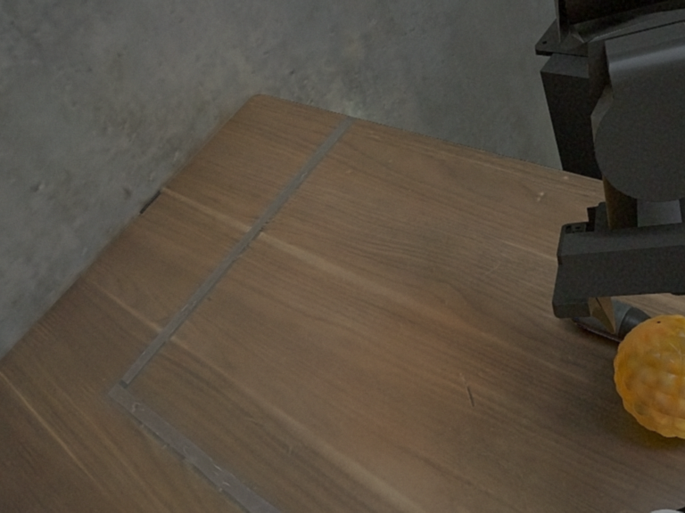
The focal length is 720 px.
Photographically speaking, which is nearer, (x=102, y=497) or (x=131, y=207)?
(x=102, y=497)

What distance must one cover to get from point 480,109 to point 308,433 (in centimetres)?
105.4

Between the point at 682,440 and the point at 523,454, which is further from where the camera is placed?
the point at 523,454

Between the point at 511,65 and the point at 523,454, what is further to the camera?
the point at 511,65

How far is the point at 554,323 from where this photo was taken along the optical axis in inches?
27.11

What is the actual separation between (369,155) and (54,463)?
539 millimetres

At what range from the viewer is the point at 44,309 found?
3.269ft

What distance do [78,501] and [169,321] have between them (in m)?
0.232

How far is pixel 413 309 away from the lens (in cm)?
76.1

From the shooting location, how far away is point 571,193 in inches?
30.53

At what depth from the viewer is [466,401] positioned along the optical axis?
674 mm

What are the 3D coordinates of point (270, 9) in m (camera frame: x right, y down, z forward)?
(-0.112, -0.385, 1.110)

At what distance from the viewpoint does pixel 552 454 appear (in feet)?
2.014

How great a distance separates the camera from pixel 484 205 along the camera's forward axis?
0.812 metres

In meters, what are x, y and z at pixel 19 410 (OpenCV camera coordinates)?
(-0.413, 0.196, 0.898)

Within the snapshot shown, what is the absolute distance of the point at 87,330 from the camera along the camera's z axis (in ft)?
3.086

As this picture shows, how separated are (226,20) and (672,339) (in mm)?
784

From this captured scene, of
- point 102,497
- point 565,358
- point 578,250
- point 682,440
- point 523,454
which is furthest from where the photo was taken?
point 102,497

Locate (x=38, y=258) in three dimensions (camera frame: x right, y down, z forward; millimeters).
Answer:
(-417, 3, 967)

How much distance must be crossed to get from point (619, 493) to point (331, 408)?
0.906 ft

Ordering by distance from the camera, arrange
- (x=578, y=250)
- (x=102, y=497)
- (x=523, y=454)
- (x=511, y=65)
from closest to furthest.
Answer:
1. (x=578, y=250)
2. (x=523, y=454)
3. (x=102, y=497)
4. (x=511, y=65)

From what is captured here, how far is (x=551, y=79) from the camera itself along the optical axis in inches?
36.01

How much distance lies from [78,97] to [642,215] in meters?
0.778
